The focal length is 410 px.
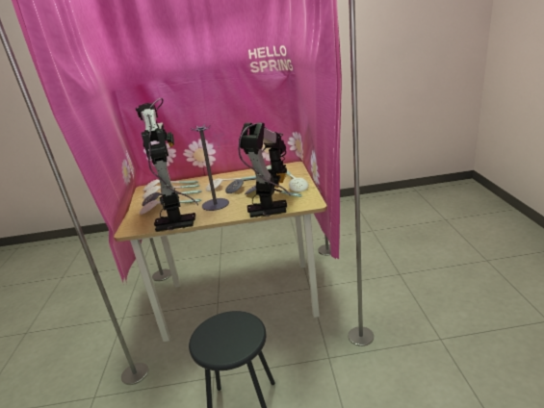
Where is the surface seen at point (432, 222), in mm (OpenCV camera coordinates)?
(1280, 152, 3175)

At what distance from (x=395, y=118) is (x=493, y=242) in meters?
1.330

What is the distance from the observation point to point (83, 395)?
6.813 ft

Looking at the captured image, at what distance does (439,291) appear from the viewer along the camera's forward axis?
95.87 inches

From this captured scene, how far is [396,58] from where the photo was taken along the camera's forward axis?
3.320m

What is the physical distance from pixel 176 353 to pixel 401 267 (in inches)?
60.01

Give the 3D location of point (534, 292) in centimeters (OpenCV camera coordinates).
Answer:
(155.2, 52.1, 231.8)

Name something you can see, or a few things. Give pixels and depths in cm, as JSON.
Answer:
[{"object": "stool", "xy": [227, 351], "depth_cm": 159.0}, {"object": "dark grey utensil rack", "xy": [216, 205], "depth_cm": 216.9}]

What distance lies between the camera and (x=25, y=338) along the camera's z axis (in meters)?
2.539

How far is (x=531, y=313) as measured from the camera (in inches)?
85.48

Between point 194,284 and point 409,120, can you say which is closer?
point 194,284

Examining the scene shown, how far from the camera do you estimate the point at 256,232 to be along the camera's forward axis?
338.8cm

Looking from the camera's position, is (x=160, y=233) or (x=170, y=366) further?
(x=170, y=366)

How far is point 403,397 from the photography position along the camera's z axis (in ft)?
5.935

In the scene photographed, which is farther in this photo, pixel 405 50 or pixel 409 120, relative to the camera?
pixel 409 120

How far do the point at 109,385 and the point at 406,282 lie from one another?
5.943ft

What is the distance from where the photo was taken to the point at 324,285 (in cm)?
263.1

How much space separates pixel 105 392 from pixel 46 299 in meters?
1.124
